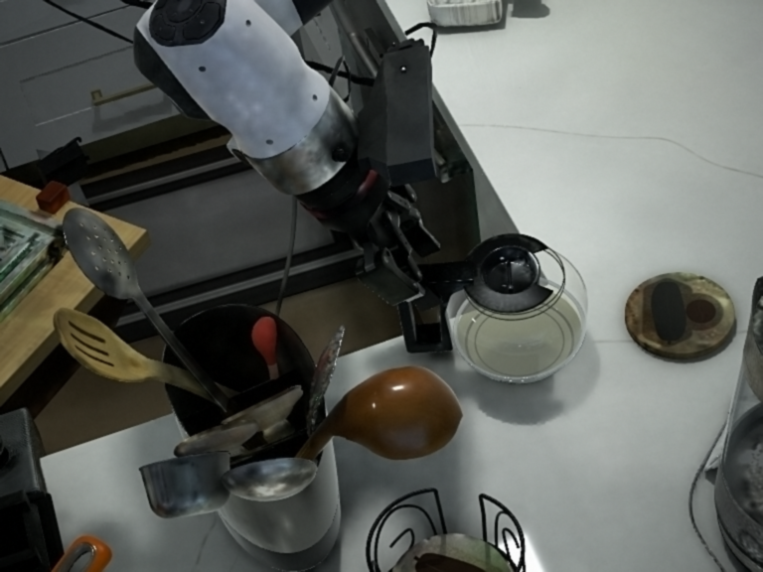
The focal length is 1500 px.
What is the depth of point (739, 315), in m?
1.38
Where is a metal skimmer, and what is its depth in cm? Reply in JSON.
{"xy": [85, 264], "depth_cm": 115.6}
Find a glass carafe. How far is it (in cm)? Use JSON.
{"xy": [538, 324], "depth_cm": 130.0}
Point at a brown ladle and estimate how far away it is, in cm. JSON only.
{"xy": [415, 422], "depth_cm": 108.2}
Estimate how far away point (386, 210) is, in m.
1.28
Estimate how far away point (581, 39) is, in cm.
167.5
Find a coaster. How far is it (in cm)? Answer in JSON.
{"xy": [692, 310], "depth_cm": 138.2}
